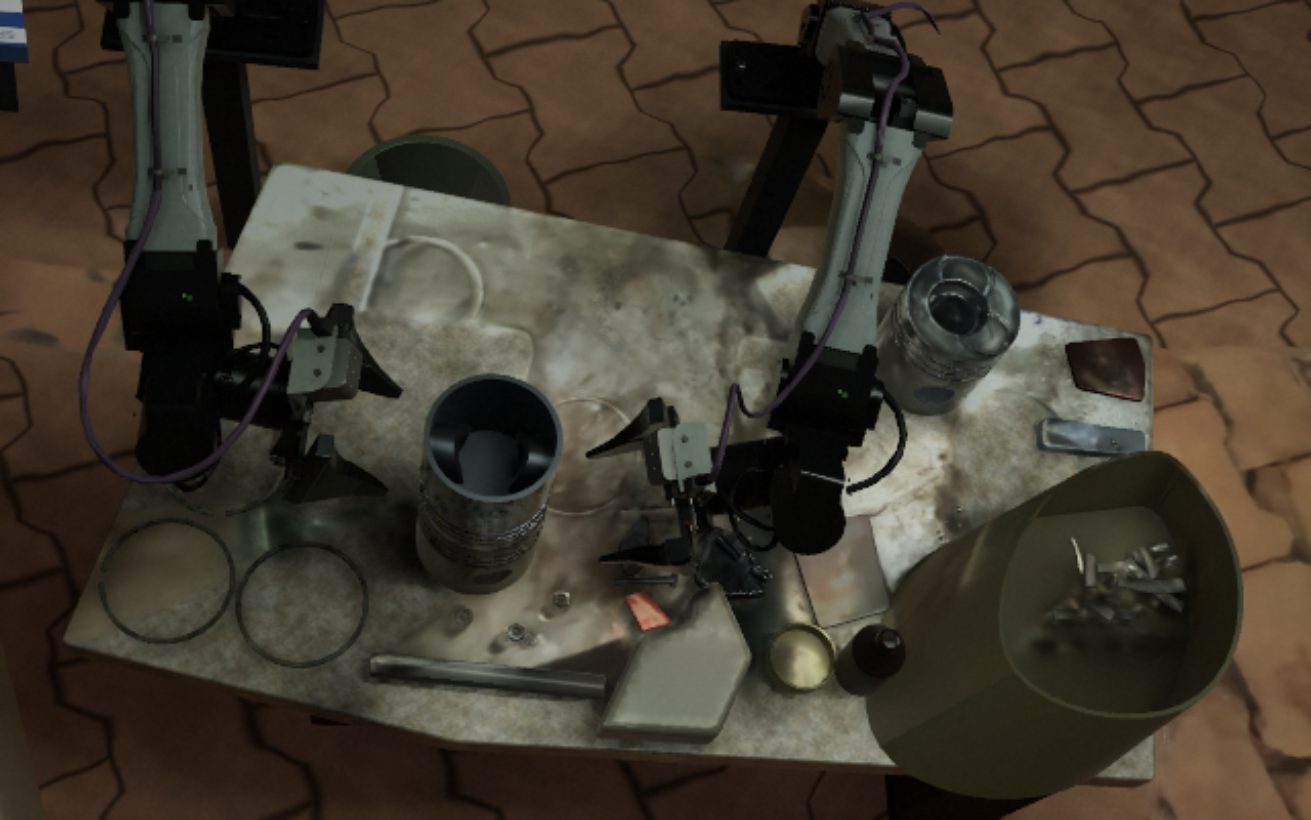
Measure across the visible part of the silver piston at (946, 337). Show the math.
Real size ~ 11.0 cm
Edge pixels: (897, 296), (989, 373)
Size in pixels = sqrt((989 - 897)**2 + (373 - 296)**2) = 120 px
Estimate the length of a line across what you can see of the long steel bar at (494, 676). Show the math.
Real size ~ 20.1 cm
Edge pixels: (368, 664), (604, 687)
Size in pixels = sqrt((604 - 368)**2 + (687 - 664)**2) = 237 px
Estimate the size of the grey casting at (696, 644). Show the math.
Real size ~ 14.5 cm
Edge pixels: (653, 741), (722, 590)
Size in pixels = sqrt((722 - 653)**2 + (741 - 590)**2) = 166 px
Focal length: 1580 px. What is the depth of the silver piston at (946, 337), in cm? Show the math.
Depth = focal length * real size / size in pixels = 1580 * 11.0 / 120 = 144.8 cm
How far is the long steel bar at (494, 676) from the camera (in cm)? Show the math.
Depth = focal length * real size / size in pixels = 1580 * 20.1 / 237 = 134.0 cm
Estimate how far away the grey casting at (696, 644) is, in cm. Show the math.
Depth = focal length * real size / size in pixels = 1580 * 14.5 / 166 = 138.0 cm
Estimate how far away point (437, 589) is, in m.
1.40
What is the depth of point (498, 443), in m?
1.29
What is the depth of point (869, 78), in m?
1.25
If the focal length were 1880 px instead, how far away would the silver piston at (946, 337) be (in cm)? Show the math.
Depth = focal length * real size / size in pixels = 1880 * 11.0 / 120 = 172.3 cm
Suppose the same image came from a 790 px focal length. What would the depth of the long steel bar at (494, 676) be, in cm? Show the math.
Depth = focal length * real size / size in pixels = 790 * 20.1 / 237 = 67.0 cm
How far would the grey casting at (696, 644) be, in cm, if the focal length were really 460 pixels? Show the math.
Depth = focal length * real size / size in pixels = 460 * 14.5 / 166 = 40.2 cm
